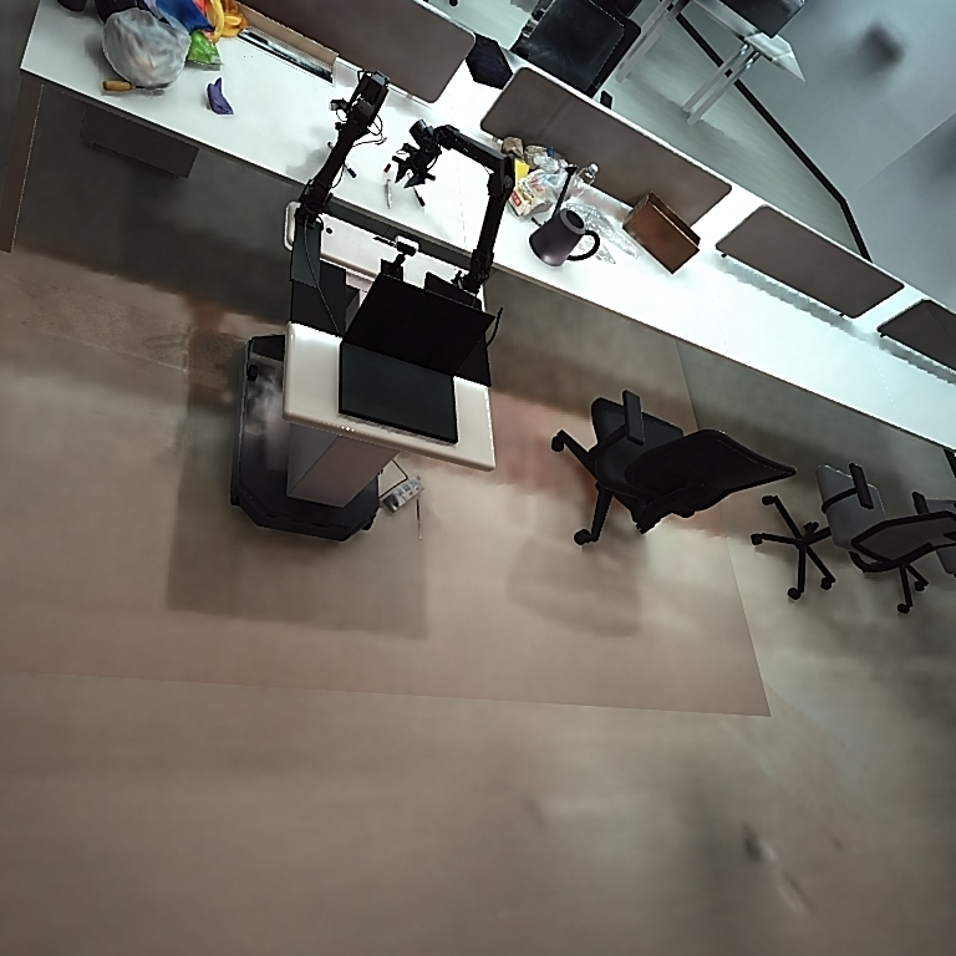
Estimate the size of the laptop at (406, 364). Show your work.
True span: about 39.3 cm
Edges: (388, 426), (429, 291)
Span in pixels = sqrt((429 - 388)^2 + (426 - 291)^2) = 141 px
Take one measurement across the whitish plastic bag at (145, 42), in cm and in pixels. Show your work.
True span: about 19.1 cm
Edges: (126, 79), (158, 20)
Span in pixels = sqrt((158 - 126)^2 + (79 - 20)^2) = 67 px
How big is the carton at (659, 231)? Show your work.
True span: about 34.6 cm
Edges: (633, 206), (689, 259)
Span in pixels = sqrt((689 - 633)^2 + (259 - 206)^2) = 77 px
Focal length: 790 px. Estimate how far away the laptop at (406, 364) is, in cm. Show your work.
Depth = focal length * true span / span in pixels = 790 * 39.3 / 141 = 220.2 cm
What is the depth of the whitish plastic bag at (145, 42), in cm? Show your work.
Depth = focal length * true span / span in pixels = 790 * 19.1 / 67 = 225.2 cm
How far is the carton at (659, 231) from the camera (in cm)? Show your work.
Depth = focal length * true span / span in pixels = 790 * 34.6 / 77 = 355.0 cm
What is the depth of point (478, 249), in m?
2.617
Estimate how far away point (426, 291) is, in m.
2.188
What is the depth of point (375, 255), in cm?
252.9
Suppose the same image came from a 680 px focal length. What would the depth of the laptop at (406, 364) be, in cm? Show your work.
Depth = focal length * true span / span in pixels = 680 * 39.3 / 141 = 189.5 cm
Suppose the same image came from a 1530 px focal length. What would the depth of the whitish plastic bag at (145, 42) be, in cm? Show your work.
Depth = focal length * true span / span in pixels = 1530 * 19.1 / 67 = 436.2 cm
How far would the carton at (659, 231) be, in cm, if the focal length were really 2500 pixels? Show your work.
Depth = focal length * true span / span in pixels = 2500 * 34.6 / 77 = 1123.4 cm
